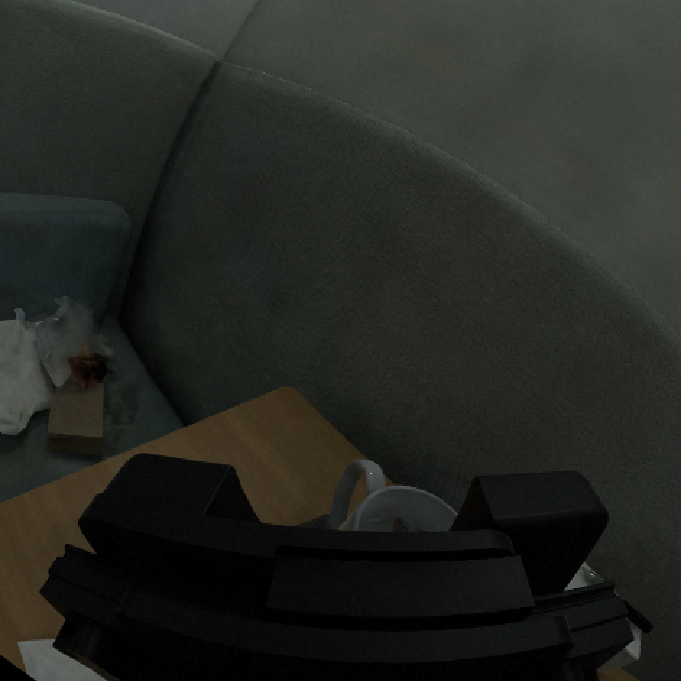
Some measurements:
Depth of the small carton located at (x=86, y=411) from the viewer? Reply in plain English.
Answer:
Along the camera's viewing axis, the small carton located at (x=86, y=411) is 19.9 inches out.
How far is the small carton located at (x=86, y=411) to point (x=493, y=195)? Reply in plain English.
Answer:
Going straight from the small carton located at (x=86, y=411) to point (x=493, y=195) covers 26.3 inches.
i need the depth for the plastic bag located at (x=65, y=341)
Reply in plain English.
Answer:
The plastic bag located at (x=65, y=341) is at a depth of 20.5 inches.
